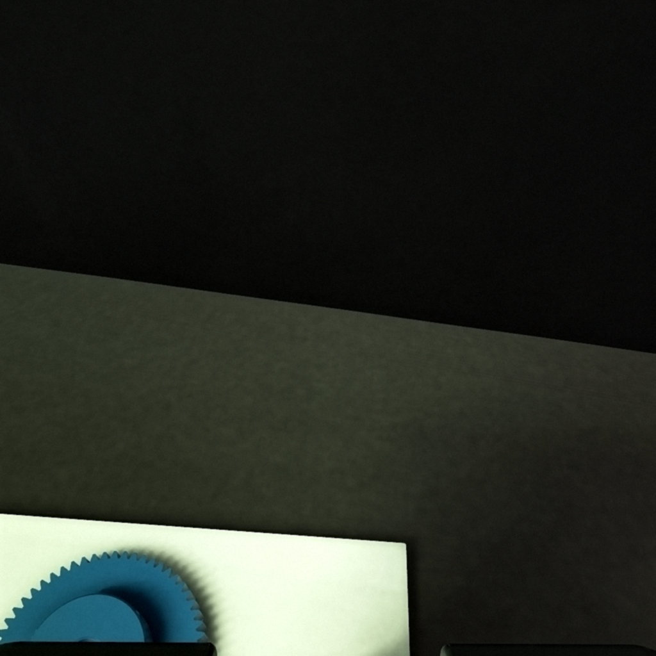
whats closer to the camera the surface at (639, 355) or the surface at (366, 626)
The surface at (366, 626), it seems.
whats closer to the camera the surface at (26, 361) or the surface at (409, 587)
The surface at (409, 587), it seems.
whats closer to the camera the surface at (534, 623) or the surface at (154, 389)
The surface at (534, 623), it seems.
